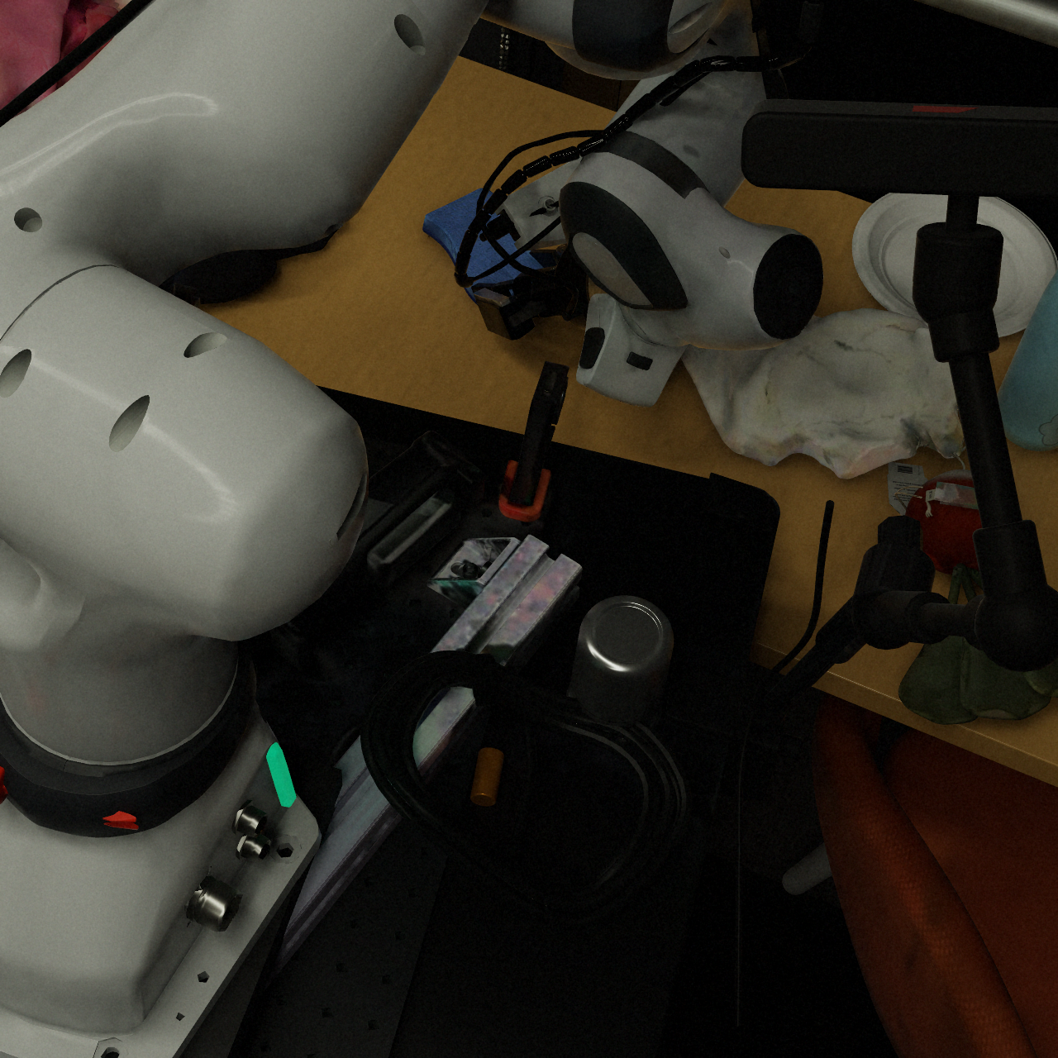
Question: How wide is the metallic cup, so I know how far to open the claw (centimetres)? Round it. Answer in a sentence.
Answer: To fit around the metallic cup, the fingers should spread 5 centimetres.

